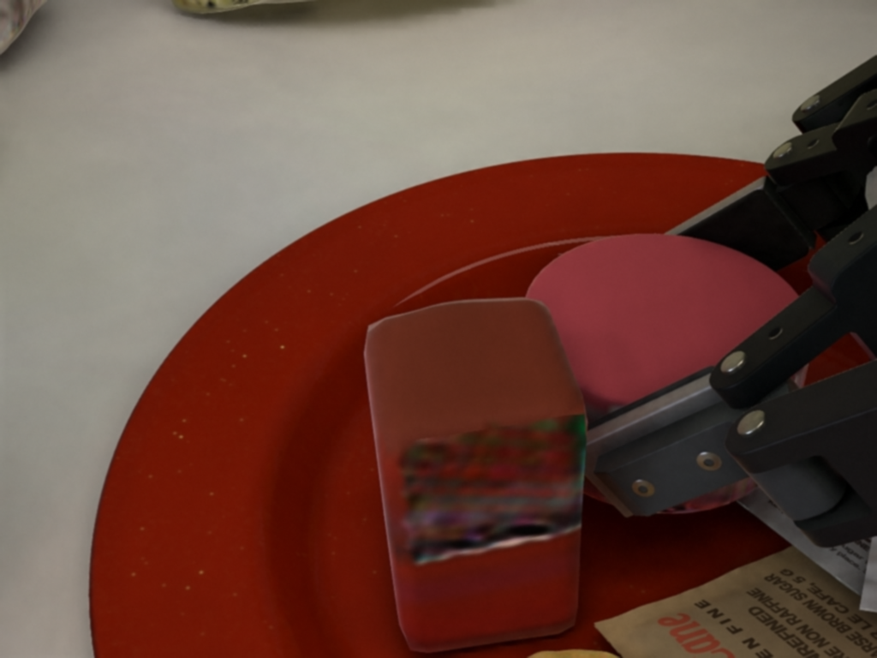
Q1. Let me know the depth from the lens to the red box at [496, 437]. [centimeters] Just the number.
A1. 18.9

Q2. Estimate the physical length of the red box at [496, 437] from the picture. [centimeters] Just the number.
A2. 7.4

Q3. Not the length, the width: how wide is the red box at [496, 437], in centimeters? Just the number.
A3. 3.8

